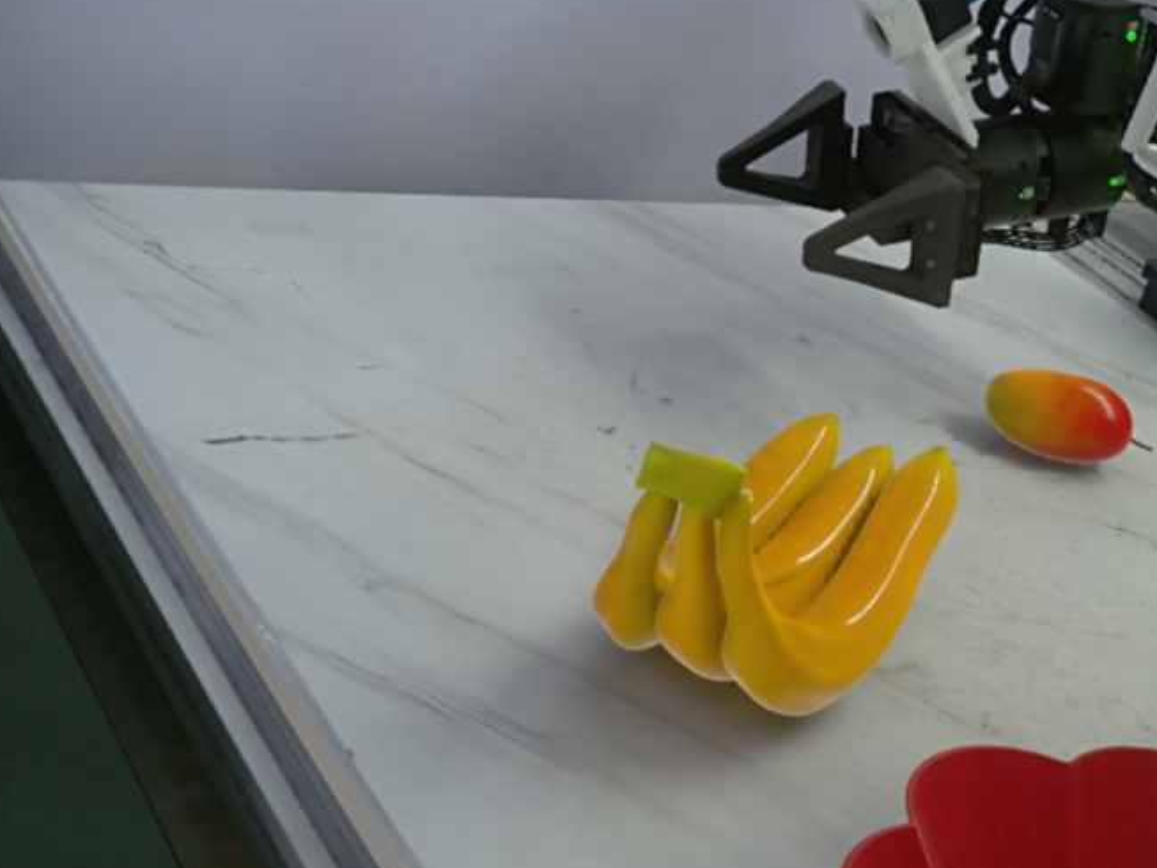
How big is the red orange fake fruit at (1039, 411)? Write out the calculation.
Real size ≈ 8.2 cm
Edge pixels: (983, 400), (1132, 430)
Size in pixels = √((1132 − 983)² + (430 − 400)²) = 152 px
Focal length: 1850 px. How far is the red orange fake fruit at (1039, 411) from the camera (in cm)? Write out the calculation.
Depth = focal length × real size / size in pixels = 1850 × 8.2 / 152 = 99.8 cm
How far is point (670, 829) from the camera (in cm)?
66.3
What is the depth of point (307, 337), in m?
0.903
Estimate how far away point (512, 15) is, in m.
1.121
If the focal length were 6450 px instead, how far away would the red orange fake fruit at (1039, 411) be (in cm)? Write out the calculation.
Depth = focal length × real size / size in pixels = 6450 × 8.2 / 152 = 348.0 cm
